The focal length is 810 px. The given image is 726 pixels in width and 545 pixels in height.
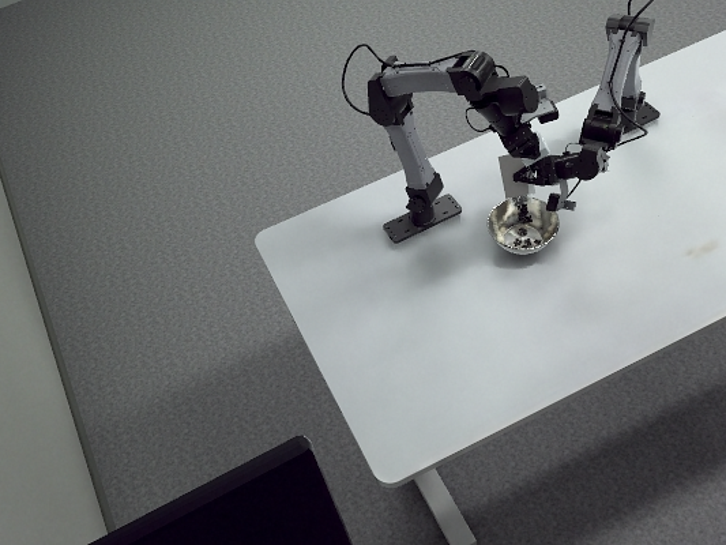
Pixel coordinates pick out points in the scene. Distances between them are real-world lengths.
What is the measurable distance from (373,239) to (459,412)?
0.541 meters

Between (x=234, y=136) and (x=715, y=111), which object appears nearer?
(x=715, y=111)

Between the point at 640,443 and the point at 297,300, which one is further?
the point at 640,443

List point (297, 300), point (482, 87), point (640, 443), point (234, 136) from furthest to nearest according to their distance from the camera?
point (234, 136) → point (640, 443) → point (297, 300) → point (482, 87)

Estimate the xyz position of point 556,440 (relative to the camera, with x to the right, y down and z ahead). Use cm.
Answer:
(59.4, 51.7, 248.3)

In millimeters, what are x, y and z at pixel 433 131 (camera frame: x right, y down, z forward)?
(299, -596, 3417)

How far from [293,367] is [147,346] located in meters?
0.558

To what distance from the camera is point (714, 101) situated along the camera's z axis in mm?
2209

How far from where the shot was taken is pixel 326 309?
1948 mm

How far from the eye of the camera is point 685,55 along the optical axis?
92.19 inches

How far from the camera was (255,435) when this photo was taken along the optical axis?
2635 millimetres

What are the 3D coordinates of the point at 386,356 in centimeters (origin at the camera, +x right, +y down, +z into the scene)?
(5.3, 19.1, 184.3)

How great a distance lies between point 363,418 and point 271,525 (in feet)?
0.958

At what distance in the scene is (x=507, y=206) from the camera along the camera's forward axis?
6.610 feet

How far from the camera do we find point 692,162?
6.828 ft

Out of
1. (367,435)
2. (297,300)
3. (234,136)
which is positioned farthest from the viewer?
(234,136)

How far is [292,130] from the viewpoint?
11.629 ft

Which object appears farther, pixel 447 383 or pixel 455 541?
pixel 455 541

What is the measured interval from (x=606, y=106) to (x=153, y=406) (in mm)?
1789

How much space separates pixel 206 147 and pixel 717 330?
2183 millimetres

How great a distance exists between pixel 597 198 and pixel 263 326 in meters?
1.334

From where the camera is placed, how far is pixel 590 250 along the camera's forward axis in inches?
76.85

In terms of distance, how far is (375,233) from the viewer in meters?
2.078
